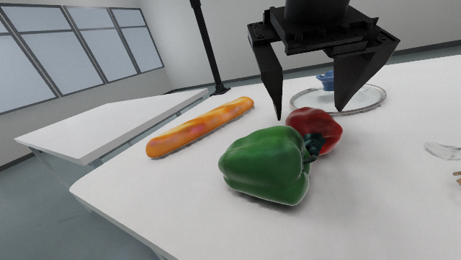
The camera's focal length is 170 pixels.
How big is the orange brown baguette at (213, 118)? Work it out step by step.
Real size: about 26.6 cm
Edges: (146, 152), (252, 99)
Apparent size = sqrt((252 - 146)^2 + (152 - 99)^2) = 119 px
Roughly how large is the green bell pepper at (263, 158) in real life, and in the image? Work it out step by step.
Real size: about 8.9 cm
Edges: (228, 148), (309, 172)
Apparent size = sqrt((309 - 228)^2 + (172 - 148)^2) = 84 px
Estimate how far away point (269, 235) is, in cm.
14.7
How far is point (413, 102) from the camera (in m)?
0.270
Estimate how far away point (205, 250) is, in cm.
14.9
